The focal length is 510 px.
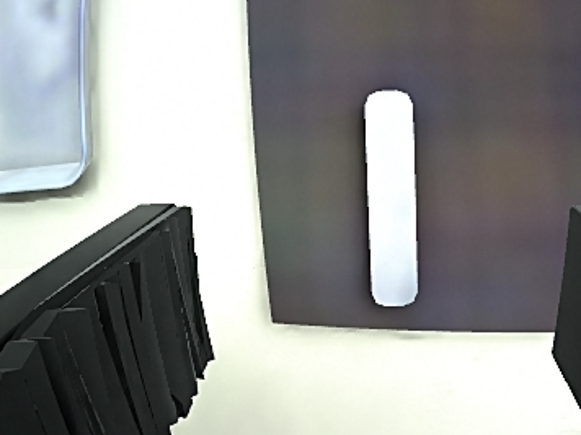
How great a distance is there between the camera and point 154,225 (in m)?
0.07

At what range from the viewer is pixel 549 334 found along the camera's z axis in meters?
0.18

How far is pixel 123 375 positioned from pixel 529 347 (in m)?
0.17

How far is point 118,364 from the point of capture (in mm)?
55

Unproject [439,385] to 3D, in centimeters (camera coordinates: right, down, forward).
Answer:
(5.9, 6.8, 19.2)

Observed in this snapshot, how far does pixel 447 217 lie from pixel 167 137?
0.363 ft

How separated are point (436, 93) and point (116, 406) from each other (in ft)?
0.49

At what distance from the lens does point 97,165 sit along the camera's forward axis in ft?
0.66

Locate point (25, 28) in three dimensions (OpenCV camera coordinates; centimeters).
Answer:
(-12.0, -8.2, 19.7)

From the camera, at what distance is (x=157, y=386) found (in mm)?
64

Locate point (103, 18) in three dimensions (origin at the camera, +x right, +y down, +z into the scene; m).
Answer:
(-0.080, -0.081, 0.193)

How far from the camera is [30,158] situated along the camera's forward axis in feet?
0.67

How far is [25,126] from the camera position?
0.667 ft

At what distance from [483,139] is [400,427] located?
0.400 feet

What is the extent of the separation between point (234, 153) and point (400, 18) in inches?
3.09

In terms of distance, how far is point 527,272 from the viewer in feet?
0.57

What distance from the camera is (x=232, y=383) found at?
0.679 feet

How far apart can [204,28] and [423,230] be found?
112 millimetres
